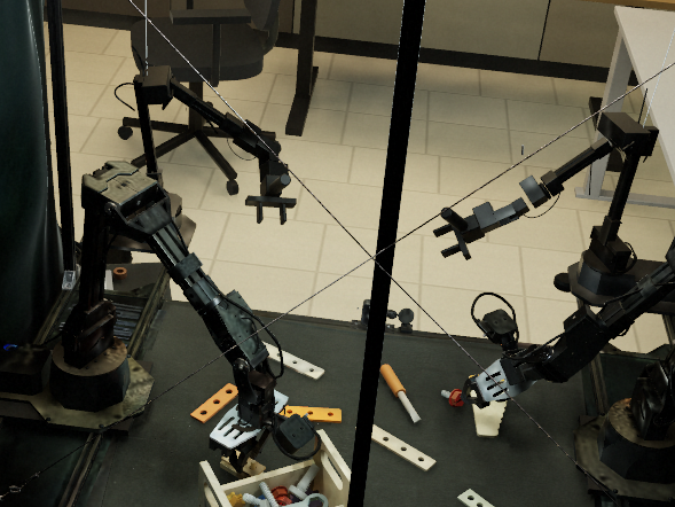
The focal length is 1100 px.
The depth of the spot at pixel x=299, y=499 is 170cm.
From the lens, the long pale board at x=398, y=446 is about 186cm away.
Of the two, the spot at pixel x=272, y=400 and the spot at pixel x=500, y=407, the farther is the spot at pixel x=500, y=407.
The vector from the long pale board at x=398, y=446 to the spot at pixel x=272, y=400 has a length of 29cm.
